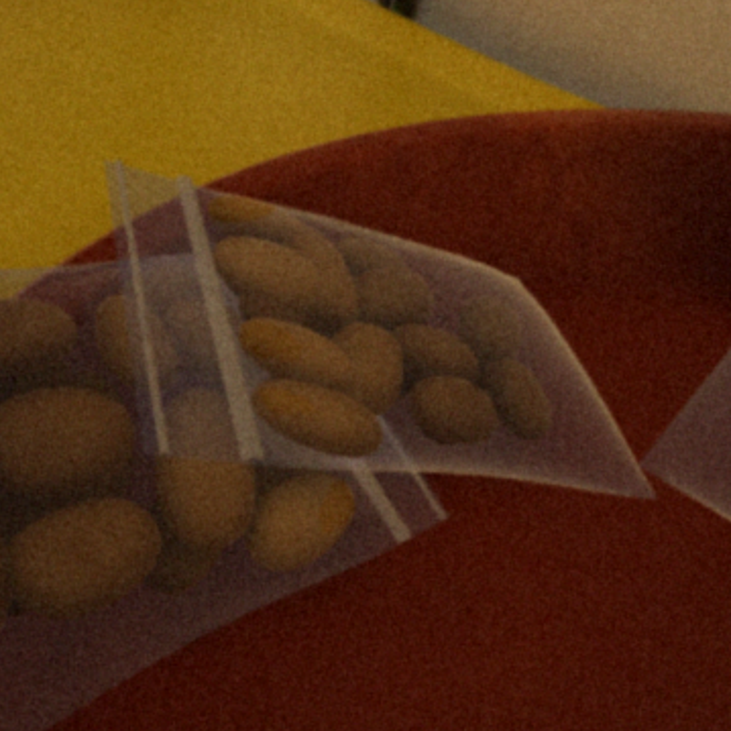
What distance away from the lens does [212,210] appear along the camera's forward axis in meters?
0.09

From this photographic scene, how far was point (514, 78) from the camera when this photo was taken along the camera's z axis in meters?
0.23

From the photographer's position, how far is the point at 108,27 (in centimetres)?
24.0

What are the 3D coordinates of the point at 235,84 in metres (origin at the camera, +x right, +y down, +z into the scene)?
(-0.045, -0.084, 0.214)

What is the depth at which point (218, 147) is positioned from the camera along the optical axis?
0.18 metres

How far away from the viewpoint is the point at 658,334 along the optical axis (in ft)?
0.45

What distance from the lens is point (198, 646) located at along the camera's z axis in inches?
2.82

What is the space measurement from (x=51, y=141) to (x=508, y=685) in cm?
16.9

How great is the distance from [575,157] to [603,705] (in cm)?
10.2

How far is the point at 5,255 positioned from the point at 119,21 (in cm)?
15.2

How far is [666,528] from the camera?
0.10 meters

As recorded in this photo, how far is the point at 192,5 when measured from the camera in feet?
0.88

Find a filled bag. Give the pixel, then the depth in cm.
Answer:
[365,377], 7.6 cm

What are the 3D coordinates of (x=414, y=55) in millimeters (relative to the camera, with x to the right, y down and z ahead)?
(11, -99, 243)
